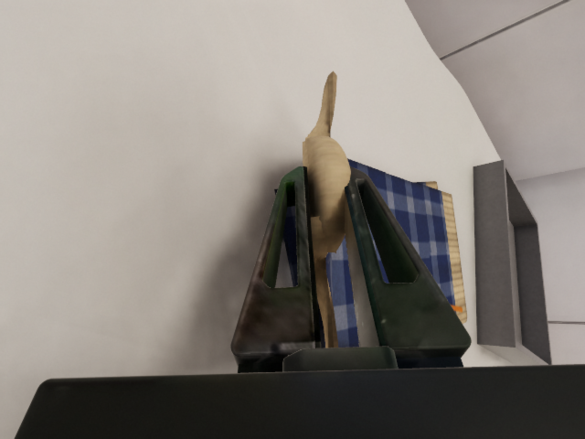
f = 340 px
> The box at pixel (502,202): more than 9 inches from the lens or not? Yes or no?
Yes
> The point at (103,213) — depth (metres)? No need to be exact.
~0.13 metres
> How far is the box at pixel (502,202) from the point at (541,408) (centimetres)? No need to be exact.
~47 centimetres
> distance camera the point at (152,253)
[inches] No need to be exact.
~6 inches
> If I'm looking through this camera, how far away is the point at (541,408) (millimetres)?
~49 millimetres
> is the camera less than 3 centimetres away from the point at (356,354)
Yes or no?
No
